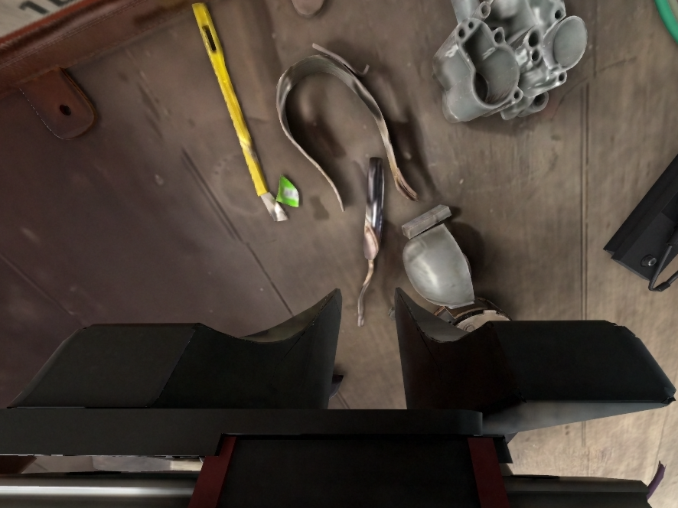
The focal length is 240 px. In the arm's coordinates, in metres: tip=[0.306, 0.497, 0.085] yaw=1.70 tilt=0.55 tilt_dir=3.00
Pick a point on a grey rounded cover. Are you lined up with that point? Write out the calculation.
Grey rounded cover: at (428, 273)
Spot straight below the gripper: (352, 240)
Error right in the image ≈ 0.070 m
Error up in the image ≈ -0.026 m
Image right, in the arm's axes = (cos(yaw), sin(yaw)) = (cos(1.70), sin(1.70)) = (-0.129, 0.992)
Image up, in the arm's axes = (-sin(yaw), cos(yaw)) = (-0.992, -0.129)
Move = error right × image right + error up × image up = 0.070 × (-0.129, 0.992) + (-0.026) × (-0.992, -0.129) = (0.017, 0.073) m
Target = tip + move = (0.306, 0.497) + (0.017, 0.073) = (0.323, 0.570) m
Length of the move = √(0.017² + 0.073²) = 0.075 m
Lined up (within 0.02 m)? 0.075 ≥ 0.02, so no
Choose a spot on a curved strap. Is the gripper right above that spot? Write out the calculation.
Curved strap: at (293, 76)
Spot straight below the gripper: (352, 240)
Error right in the image ≈ -0.040 m
Error up in the image ≈ 0.136 m
Image right, in the arm's axes = (cos(yaw), sin(yaw)) = (cos(1.70), sin(1.70)) = (-0.129, 0.992)
Image up, in the arm's axes = (-sin(yaw), cos(yaw)) = (-0.992, -0.129)
Move = error right × image right + error up × image up = -0.040 × (-0.129, 0.992) + 0.136 × (-0.992, -0.129) = (-0.130, -0.057) m
Target = tip + move = (0.306, 0.497) + (-0.130, -0.057) = (0.176, 0.440) m
Length of the move = √((-0.130)² + (-0.057)²) = 0.142 m
Lined up (within 0.02 m)? 0.142 ≥ 0.02, so no
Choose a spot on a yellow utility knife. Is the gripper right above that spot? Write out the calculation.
Yellow utility knife: at (240, 129)
Spot straight below the gripper: (352, 240)
Error right in the image ≈ -0.091 m
Error up in the image ≈ 0.103 m
Image right, in the arm's axes = (cos(yaw), sin(yaw)) = (cos(1.70), sin(1.70)) = (-0.129, 0.992)
Image up, in the arm's axes = (-sin(yaw), cos(yaw)) = (-0.992, -0.129)
Move = error right × image right + error up × image up = -0.091 × (-0.129, 0.992) + 0.103 × (-0.992, -0.129) = (-0.090, -0.104) m
Target = tip + move = (0.306, 0.497) + (-0.090, -0.104) = (0.216, 0.393) m
Length of the move = √((-0.090)² + (-0.104)²) = 0.138 m
Lined up (within 0.02 m)? 0.138 ≥ 0.02, so no
